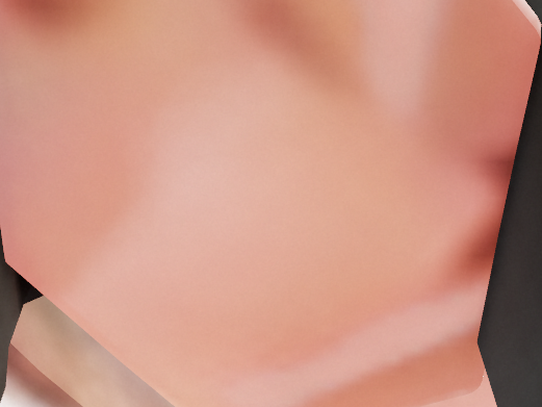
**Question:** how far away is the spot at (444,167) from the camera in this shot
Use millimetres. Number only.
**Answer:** 59

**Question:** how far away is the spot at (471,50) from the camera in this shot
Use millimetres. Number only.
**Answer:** 54

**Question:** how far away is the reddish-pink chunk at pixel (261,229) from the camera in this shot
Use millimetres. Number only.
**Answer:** 62

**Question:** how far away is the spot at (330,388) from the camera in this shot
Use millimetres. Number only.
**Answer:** 70

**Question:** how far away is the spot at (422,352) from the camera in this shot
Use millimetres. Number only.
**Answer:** 68

